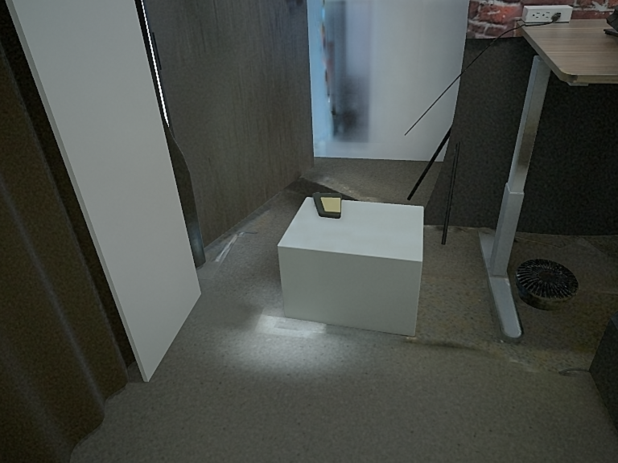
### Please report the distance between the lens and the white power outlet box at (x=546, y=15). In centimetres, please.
153

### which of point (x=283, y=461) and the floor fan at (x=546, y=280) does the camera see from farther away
floor fan at (x=546, y=280)

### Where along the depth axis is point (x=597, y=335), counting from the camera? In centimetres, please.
152

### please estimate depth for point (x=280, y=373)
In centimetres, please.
145

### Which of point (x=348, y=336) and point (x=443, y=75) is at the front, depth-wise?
point (x=348, y=336)

